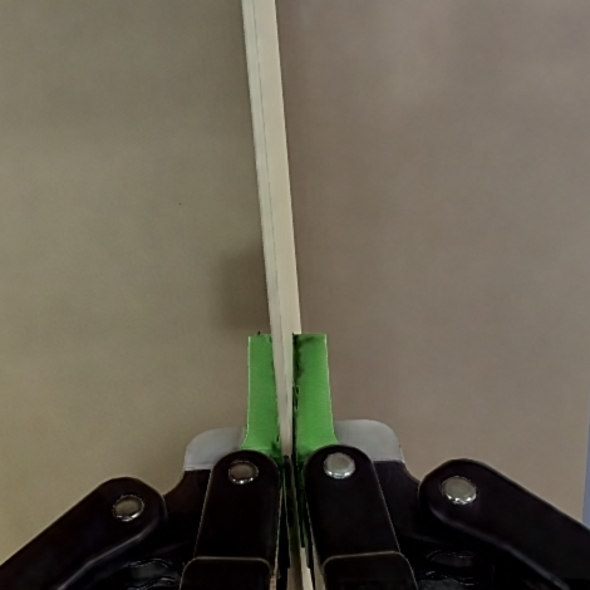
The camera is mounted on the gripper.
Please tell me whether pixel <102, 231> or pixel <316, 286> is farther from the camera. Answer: Pixel <316, 286>.
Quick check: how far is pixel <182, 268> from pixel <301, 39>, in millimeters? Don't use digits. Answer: Ninety millimetres.
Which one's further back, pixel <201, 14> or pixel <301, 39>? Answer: Pixel <301, 39>.
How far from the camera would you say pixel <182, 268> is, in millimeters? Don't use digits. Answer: Two hundred thirty-eight millimetres.
